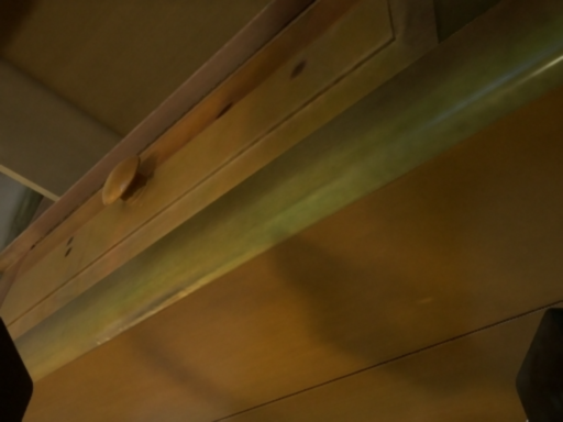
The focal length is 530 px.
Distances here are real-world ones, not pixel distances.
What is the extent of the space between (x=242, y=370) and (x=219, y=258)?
0.07 meters

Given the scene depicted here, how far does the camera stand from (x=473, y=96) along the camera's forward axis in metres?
0.12

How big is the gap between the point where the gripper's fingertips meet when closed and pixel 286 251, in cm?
6.6

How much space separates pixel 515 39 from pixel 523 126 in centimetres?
2.0

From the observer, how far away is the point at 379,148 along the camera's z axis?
140 millimetres

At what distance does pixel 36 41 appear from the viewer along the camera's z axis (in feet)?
2.16

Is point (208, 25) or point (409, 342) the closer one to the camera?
point (409, 342)

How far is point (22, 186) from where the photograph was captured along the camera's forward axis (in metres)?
1.26

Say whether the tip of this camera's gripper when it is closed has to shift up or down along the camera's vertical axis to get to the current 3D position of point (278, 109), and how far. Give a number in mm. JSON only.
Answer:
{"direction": "up", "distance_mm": 73}

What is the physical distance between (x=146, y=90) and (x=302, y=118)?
470 millimetres

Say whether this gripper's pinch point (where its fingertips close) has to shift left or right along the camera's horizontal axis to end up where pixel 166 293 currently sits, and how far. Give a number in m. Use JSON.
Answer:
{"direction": "left", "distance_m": 0.040}

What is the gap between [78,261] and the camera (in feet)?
1.43

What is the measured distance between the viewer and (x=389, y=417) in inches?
9.89

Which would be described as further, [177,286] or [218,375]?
[218,375]

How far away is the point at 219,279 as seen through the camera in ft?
0.59

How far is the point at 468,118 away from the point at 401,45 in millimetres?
140

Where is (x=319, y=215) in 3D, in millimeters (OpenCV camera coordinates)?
(11, 1, 153)

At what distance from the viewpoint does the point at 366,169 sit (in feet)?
0.47

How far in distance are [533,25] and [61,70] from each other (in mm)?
677

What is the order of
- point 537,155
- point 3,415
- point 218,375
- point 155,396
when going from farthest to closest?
point 155,396 > point 218,375 > point 537,155 > point 3,415

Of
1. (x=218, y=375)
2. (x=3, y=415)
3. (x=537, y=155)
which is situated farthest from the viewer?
(x=218, y=375)

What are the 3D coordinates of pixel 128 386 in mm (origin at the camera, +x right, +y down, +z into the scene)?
(-71, 81, 247)

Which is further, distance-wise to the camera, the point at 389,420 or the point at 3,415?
the point at 389,420

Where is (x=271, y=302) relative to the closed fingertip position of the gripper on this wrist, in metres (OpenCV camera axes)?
(-0.003, 0.018, 0.088)

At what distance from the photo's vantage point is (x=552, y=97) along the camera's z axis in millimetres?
119

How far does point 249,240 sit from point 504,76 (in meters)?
0.09

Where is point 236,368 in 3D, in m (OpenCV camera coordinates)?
(-0.019, 0.067, 0.226)
